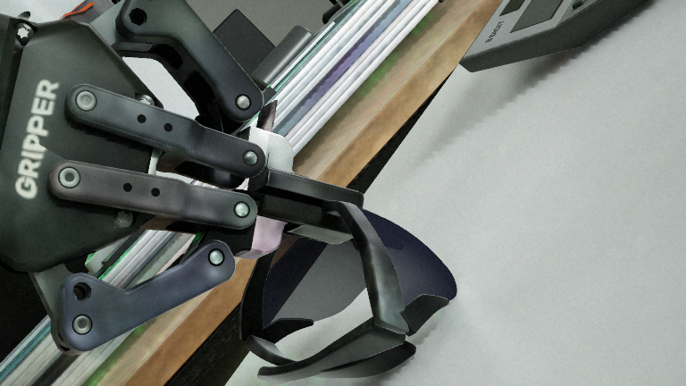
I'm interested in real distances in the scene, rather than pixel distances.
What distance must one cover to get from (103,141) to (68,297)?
2.02 inches

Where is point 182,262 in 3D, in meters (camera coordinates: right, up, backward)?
(-0.051, -0.022, -0.357)

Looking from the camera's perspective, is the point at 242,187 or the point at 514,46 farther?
the point at 242,187

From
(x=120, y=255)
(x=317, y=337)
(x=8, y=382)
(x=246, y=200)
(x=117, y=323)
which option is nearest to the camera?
(x=117, y=323)

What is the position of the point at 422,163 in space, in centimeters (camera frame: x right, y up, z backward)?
(3.8, 1.4, -53.6)

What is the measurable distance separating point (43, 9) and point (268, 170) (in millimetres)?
441

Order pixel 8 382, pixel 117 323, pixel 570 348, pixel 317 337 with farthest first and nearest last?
pixel 8 382
pixel 317 337
pixel 117 323
pixel 570 348

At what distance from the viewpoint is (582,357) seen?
0.252 meters

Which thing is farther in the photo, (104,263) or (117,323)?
(104,263)

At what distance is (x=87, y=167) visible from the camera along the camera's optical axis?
346 mm

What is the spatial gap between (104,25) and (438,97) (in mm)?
297

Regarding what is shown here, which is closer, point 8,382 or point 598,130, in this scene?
point 598,130

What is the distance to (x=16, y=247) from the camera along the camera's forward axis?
0.340 meters

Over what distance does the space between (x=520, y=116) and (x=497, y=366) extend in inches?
7.54

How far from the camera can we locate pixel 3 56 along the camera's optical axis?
326 mm

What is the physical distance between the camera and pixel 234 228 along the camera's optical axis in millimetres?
368

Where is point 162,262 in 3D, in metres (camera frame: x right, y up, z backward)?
(-0.122, -0.047, -0.755)

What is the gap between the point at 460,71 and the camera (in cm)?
64.1

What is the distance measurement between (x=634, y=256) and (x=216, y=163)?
150 millimetres

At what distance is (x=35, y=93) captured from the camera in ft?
1.148

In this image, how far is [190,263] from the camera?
35.6cm

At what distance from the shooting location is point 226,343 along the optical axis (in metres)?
0.691

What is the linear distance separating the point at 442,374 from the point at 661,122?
97 mm
